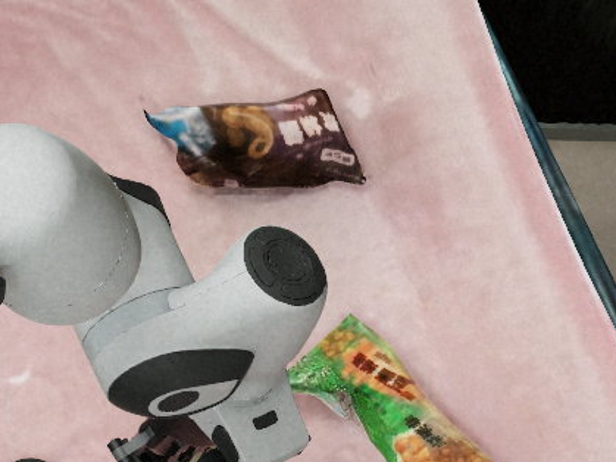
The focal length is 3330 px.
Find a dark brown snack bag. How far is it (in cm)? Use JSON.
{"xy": [290, 144], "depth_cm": 287.0}
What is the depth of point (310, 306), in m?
2.426
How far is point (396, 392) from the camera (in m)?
2.778
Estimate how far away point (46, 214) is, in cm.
210.4
